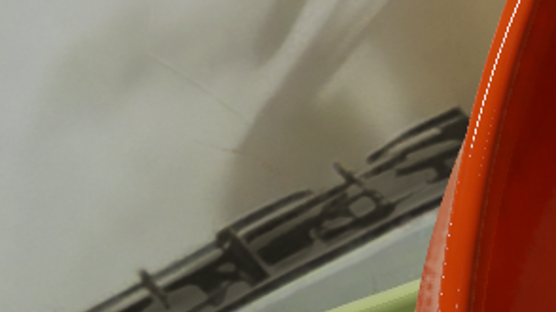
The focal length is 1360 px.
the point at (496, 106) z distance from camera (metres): 0.084
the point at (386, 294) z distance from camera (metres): 0.405
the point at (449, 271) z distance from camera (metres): 0.081
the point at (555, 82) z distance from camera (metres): 0.131
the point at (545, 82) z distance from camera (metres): 0.129
